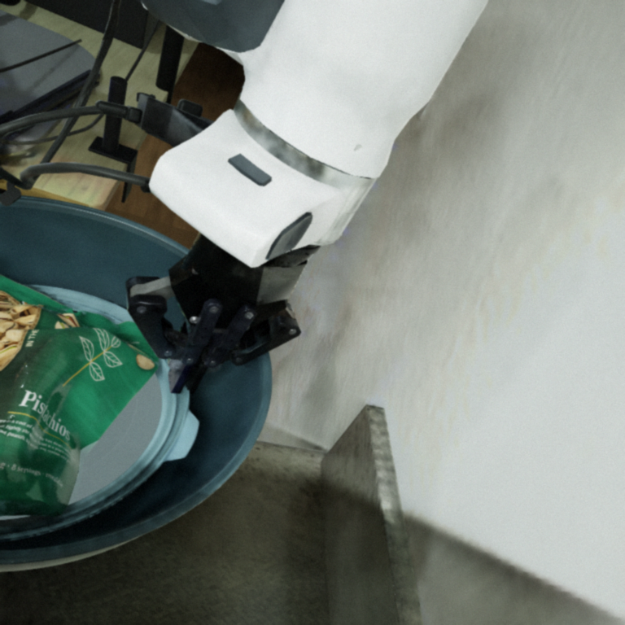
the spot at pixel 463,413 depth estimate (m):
0.31
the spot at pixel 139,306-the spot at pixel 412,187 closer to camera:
spot at pixel 139,306
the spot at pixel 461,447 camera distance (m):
0.31
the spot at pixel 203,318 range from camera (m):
0.32
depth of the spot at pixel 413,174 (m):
0.48
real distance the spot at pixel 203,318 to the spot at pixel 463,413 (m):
0.18
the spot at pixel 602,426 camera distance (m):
0.22
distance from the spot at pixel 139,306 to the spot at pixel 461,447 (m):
0.22
